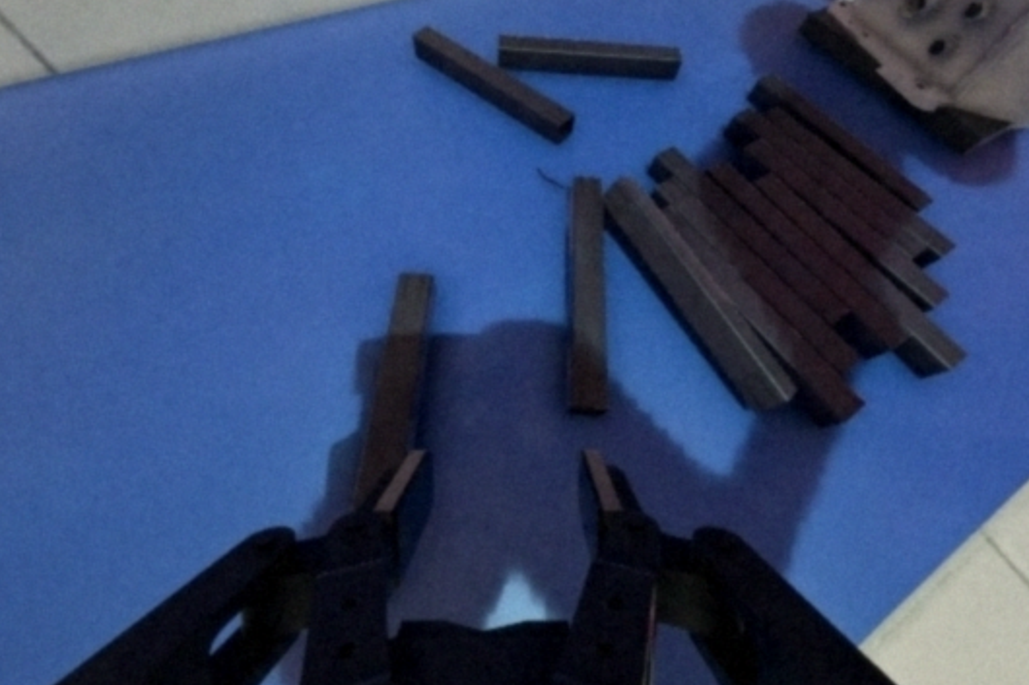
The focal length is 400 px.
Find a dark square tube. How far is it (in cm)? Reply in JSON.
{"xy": [408, 350], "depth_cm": 22.7}
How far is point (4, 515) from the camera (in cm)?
19.9
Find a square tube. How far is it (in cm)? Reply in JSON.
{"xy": [880, 334], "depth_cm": 25.0}
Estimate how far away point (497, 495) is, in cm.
21.6
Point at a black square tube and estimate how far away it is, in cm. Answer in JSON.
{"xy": [546, 47], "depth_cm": 36.1}
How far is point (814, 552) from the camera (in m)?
0.213
